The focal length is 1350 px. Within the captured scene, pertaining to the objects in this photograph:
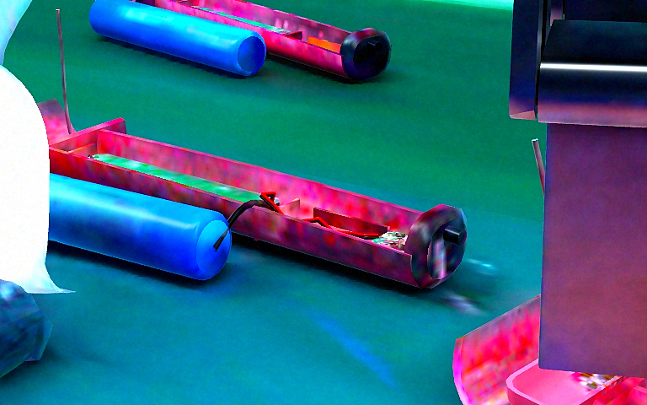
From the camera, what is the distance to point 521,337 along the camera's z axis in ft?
1.28

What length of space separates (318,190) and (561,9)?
247mm

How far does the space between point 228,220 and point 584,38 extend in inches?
10.49

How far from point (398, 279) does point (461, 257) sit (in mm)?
26

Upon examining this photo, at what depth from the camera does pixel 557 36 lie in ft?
0.74

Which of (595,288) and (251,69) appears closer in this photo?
(595,288)

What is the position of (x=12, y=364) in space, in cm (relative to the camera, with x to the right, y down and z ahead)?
(-9.5, 4.9, 41.1)

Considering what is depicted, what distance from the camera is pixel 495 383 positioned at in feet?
1.23

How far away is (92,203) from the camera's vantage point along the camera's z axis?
0.49 meters

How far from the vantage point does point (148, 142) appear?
562mm

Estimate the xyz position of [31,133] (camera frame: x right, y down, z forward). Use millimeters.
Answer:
(-96, -23, 443)

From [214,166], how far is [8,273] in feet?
0.45

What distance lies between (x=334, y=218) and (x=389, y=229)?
25 millimetres

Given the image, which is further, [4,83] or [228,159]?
[228,159]

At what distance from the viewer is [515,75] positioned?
21.3 cm

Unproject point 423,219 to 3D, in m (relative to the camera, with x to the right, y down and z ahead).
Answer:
(0.034, 0.006, 0.455)

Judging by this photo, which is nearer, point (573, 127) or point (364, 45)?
point (573, 127)

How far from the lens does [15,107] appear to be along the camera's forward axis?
1.453ft

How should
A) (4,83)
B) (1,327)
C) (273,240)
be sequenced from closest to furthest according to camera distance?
(1,327)
(4,83)
(273,240)

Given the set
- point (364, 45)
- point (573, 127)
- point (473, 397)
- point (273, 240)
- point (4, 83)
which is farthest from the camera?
point (364, 45)

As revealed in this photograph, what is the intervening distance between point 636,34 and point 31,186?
258 millimetres

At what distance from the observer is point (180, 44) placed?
0.76 meters

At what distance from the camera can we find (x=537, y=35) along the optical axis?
21.2 cm
